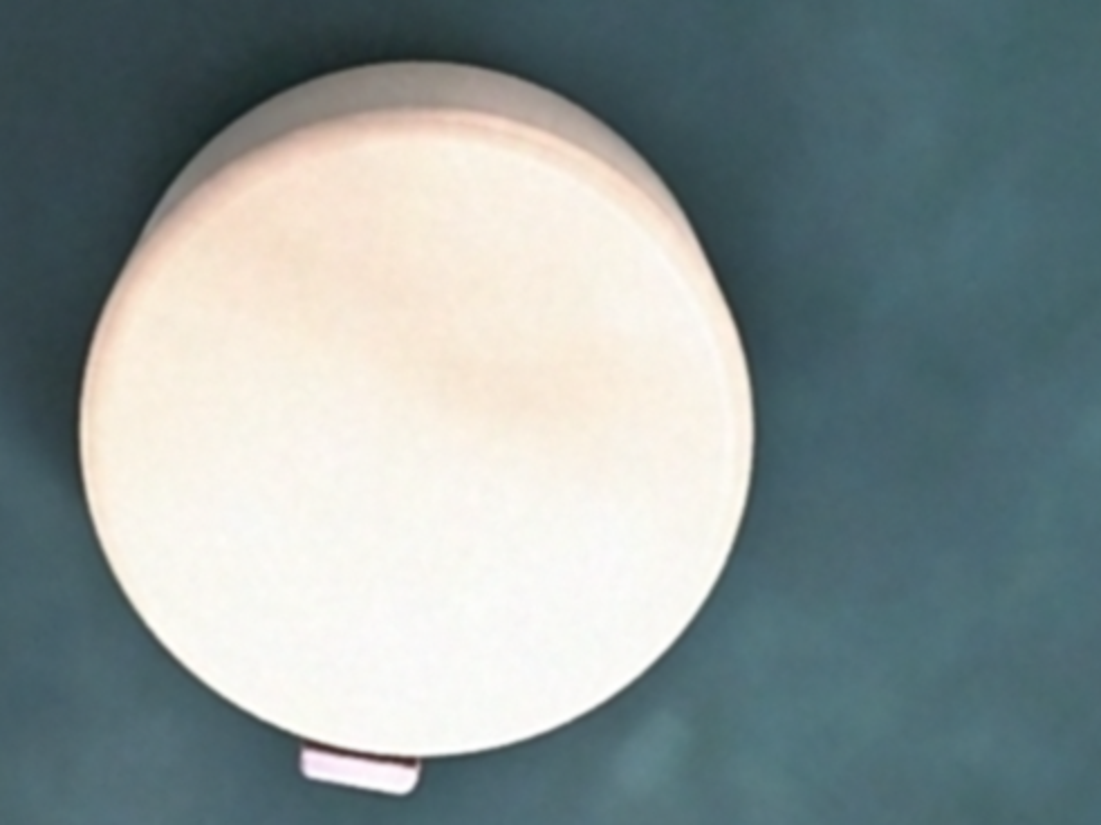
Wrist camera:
How wide must the gripper open to fit around the white cylinder located at column 438, row 514? Round it. Use a full sentence. Answer: Side to side, the width of the white cylinder located at column 438, row 514 is about 2 inches.
What distance separates the white cylinder located at column 438, row 514 from the camera? Round it. Use a full sentence. Answer: From the lens, the white cylinder located at column 438, row 514 is about 8 inches away.
